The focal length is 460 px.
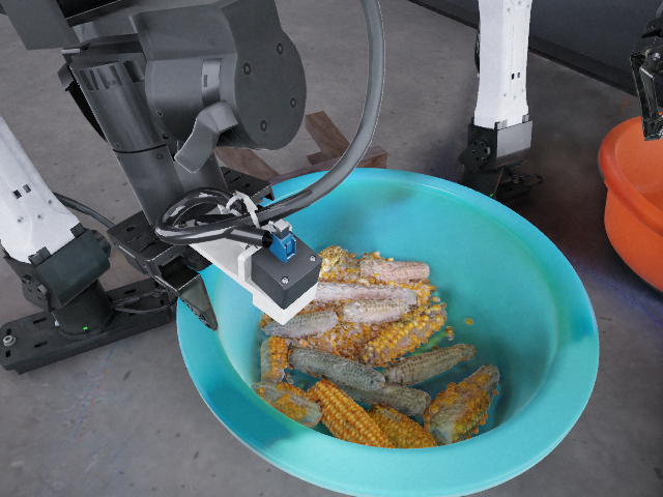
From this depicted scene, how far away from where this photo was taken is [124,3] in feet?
0.815

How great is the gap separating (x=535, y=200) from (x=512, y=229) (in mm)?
316

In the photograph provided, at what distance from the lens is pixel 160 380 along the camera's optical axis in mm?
552

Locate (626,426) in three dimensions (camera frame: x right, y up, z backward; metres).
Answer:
(0.332, -0.200, -0.516)

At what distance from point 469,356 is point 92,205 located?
65.9cm

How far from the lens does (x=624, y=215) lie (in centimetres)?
65.5

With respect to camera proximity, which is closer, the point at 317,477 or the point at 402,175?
the point at 317,477

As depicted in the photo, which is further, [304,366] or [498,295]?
[498,295]

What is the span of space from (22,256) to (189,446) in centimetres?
26.0

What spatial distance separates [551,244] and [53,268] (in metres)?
0.536

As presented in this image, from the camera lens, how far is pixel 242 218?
245 millimetres

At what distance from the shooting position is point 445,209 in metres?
0.602

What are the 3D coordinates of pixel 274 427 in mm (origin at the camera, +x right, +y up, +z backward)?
(-45, -141, -362)

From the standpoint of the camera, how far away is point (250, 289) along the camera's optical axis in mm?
271

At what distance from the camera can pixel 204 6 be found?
7.45 inches

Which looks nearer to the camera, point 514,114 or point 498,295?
point 498,295

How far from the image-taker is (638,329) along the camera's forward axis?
613 mm
